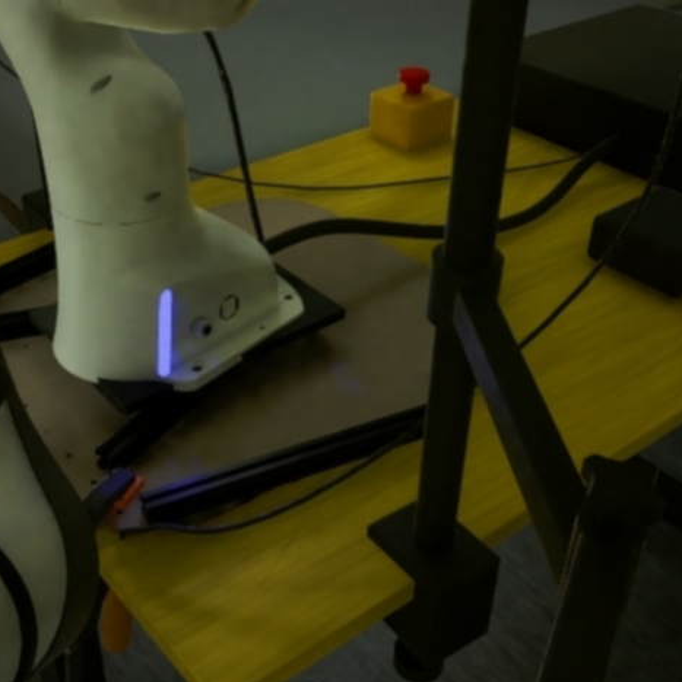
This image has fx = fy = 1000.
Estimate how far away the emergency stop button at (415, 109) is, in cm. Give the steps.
Actual size ≈ 10.7 cm
Edge pixels: (370, 109), (454, 109)
Size in the image = 454 - 370 = 84 px
Distance = focal length × actual size / size in the image = 1000 × 10.7 / 84 = 127.4 cm
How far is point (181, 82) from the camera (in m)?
2.168
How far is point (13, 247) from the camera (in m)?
1.077
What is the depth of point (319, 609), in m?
0.668
